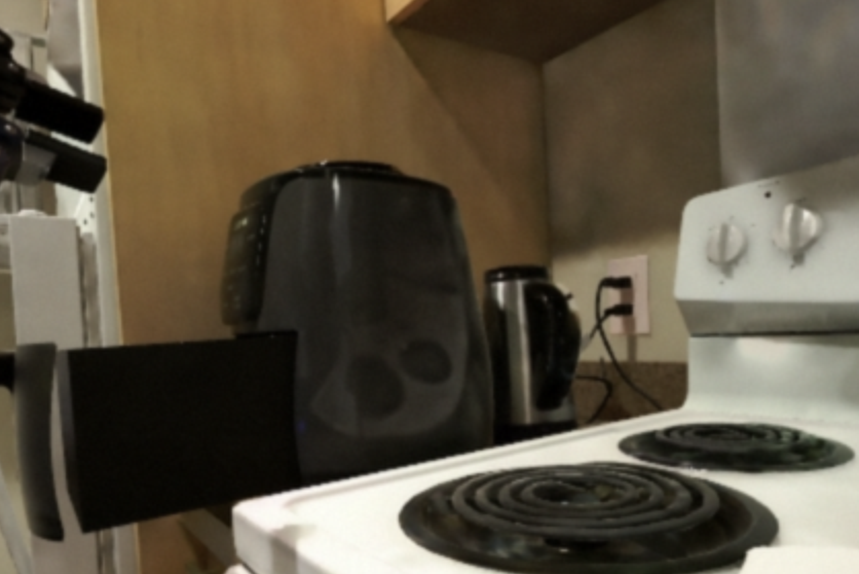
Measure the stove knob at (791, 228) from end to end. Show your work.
Actual size ≈ 4.4 cm
Edge pixels: (778, 220), (815, 243)
Apparent size = √((815 − 778)² + (243 − 220)²) = 44 px
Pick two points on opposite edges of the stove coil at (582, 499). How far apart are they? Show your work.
Actual size ≈ 16.3 cm
Edge pixels: (466, 482), (706, 519)
Apparent size = √((706 − 466)² + (519 − 482)²) = 243 px
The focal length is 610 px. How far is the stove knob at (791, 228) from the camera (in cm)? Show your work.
Depth = focal length × actual size / apparent size = 610 × 4.4 / 44 = 61.0 cm
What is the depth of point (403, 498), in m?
0.450
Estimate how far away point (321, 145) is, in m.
0.825
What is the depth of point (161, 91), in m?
0.712
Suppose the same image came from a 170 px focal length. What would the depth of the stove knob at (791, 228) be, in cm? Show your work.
Depth = focal length × actual size / apparent size = 170 × 4.4 / 44 = 17.0 cm
